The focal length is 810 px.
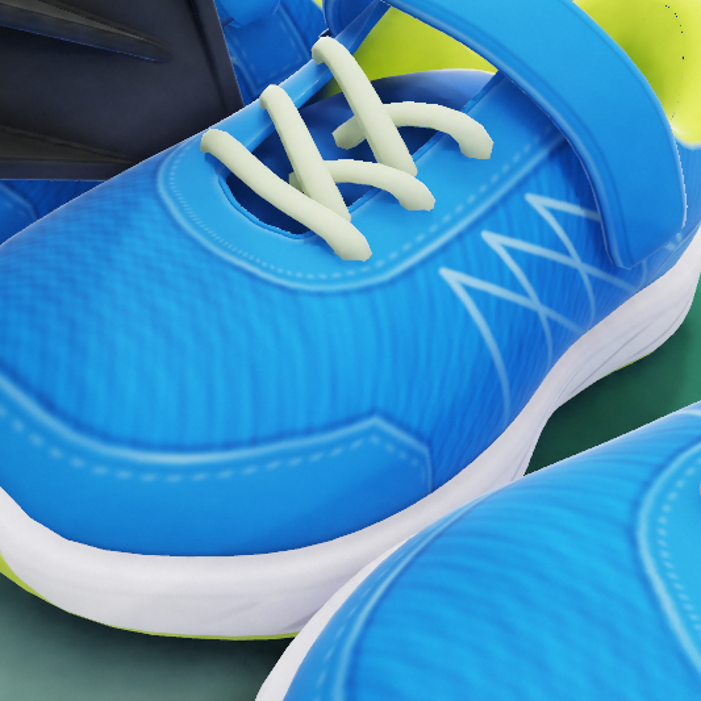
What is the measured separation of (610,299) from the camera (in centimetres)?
14.3

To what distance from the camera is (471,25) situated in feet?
0.362

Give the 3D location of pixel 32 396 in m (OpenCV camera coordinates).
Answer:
(-0.037, 0.005, 0.095)

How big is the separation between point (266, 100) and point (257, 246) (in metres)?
0.027

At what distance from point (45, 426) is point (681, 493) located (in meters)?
0.069

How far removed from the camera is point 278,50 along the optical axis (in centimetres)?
15.5

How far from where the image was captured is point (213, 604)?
10.5 centimetres

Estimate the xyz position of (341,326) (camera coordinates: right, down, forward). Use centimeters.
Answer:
(-0.2, -0.4, 10.7)

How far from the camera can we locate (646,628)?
0.081m

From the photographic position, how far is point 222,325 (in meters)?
0.103

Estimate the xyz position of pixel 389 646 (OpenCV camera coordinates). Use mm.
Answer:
(3, 25, 82)

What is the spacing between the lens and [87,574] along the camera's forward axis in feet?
0.323

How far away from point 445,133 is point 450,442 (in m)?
0.044

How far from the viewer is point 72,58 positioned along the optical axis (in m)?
0.117

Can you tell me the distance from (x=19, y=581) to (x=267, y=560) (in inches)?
1.15

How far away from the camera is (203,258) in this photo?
10.8 centimetres
